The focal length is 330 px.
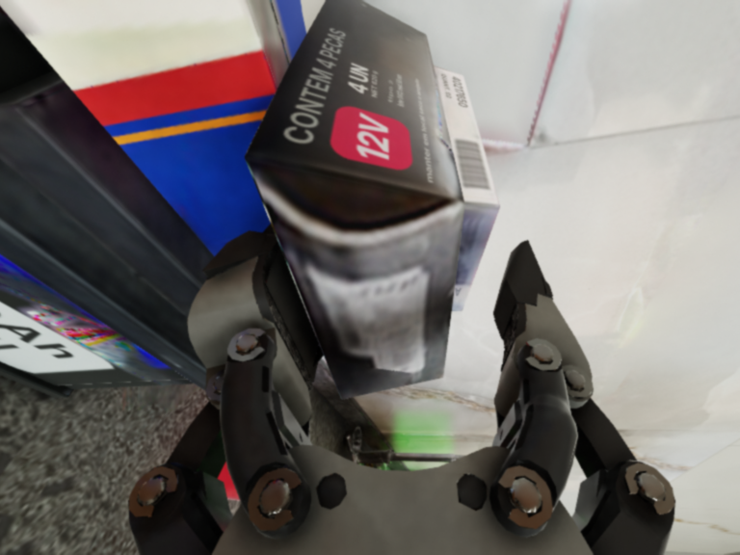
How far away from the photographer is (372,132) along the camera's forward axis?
0.089 meters

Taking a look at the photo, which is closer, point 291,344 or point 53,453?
point 291,344

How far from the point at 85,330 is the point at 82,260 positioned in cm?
6.7

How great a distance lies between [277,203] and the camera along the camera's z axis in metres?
0.075

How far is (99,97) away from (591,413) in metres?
0.152

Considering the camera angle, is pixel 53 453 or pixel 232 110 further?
pixel 53 453

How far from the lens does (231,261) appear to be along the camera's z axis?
8.7cm

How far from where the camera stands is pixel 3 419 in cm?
23.1

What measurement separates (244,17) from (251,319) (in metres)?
0.067

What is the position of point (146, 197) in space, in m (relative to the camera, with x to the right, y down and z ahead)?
(-0.087, -0.032, 0.141)

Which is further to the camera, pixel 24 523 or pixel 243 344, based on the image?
pixel 24 523

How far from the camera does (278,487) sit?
5.7cm

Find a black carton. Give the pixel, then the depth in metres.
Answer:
[348,226], 0.083 metres

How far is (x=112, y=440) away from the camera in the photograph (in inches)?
11.37

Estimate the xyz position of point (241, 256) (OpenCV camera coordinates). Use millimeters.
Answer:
(-33, -5, 89)

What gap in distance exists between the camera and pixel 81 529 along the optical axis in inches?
10.36

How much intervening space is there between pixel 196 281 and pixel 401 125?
0.118 meters

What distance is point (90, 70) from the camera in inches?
3.52
